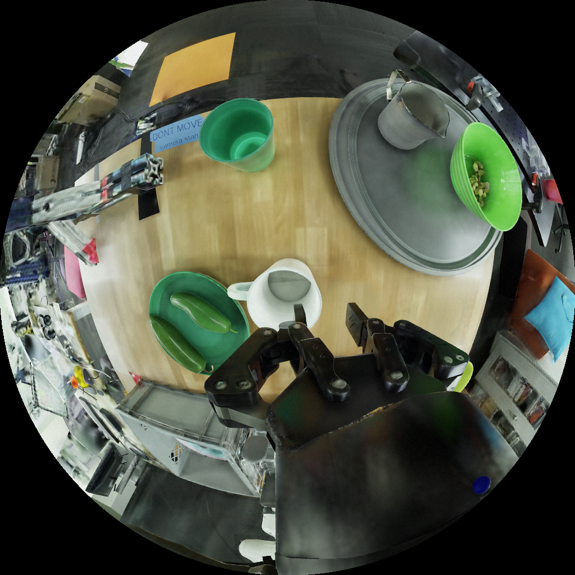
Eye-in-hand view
In gripper-forward terms, how far away is the green vegetable located at column 167, row 335 from the tips (cm)? Answer in a sentence. Only counting the approach direction, the green vegetable located at column 167, row 335 is forward of the fingertip plane by 9 centimeters.
What's the along-axis gap between the gripper tips and the bright green bowl located at column 496, row 210 (cm)? Answer in a sentence. Depth-wise, along the approach, the bright green bowl located at column 496, row 210 lies in front of the fingers by 4 centimeters.
What move in the plane perpendicular to the gripper's axis makes the tool tip face the green vegetable located at column 167, row 335 head-on (cm)? Answer in a sentence. For a straight-on approach to the green vegetable located at column 167, row 335, shift the end effector 23 centimeters left and 9 centimeters down.
Which direction and how far sideways to align the fingertips with the green cup located at column 229, row 139 (cm)? Answer in a sentence. Measured left/right from the fingertips, the green cup located at column 229, row 139 sits 10 centimeters left.
Determine the displacement, expressed in the gripper frame, that brings the fingertips to the silver metal pitcher located at column 400, row 116. In cm, please. Answer in a sentence. The three-part move needed to put the fingertips on the silver metal pitcher located at column 400, row 116 is 9 centimeters right, 21 centimeters up and 3 centimeters forward.
